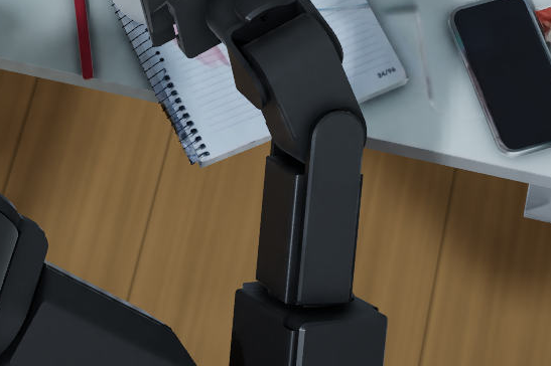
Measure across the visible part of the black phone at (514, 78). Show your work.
Actual size ≈ 15.3 cm
Edge pixels: (483, 0), (543, 149)
Size in pixels = √((543 − 483)² + (149 − 0)²) = 161 px
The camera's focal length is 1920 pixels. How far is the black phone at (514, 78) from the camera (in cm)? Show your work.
Depth = focal length × actual size / size in pixels = 1920 × 15.3 / 161 = 182.5 cm
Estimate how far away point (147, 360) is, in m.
1.371
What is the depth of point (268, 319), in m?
1.446
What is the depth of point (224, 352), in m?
2.415
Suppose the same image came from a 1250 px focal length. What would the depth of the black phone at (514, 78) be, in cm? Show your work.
Depth = focal length × actual size / size in pixels = 1250 × 15.3 / 161 = 118.8 cm
